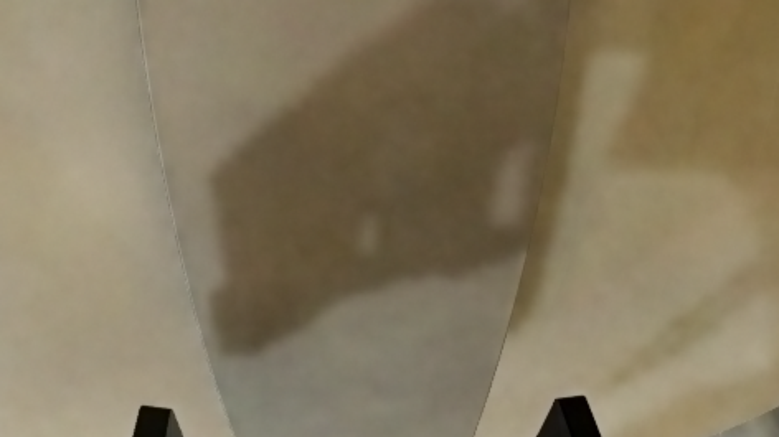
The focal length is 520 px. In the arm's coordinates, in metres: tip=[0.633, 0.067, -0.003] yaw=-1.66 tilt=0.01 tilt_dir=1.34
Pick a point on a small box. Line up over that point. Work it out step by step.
Small box: pixel (337, 144)
Going straight down, the gripper lands at: (363, 367)
Gap right in the picture ≈ -0.009 m
Gap up in the picture ≈ 0.062 m
Picture right, in the arm's axes = (cos(yaw), sin(yaw)) = (cos(-1.66), sin(-1.66)) = (-0.089, -0.996)
Picture up, in the arm's axes = (-sin(yaw), cos(yaw)) = (0.996, -0.089)
Move = gap right × picture right + gap up × picture up = -0.009 × (-0.089, -0.996) + 0.062 × (0.996, -0.089) = (0.063, 0.003) m
New position = tip + move = (0.633, 0.067) + (0.063, 0.003) = (0.696, 0.070) m
Distance to move = √(0.063² + 0.003²) = 0.063 m
Lined up before moving (within 0.02 m)? 0.063 ≥ 0.02, so no
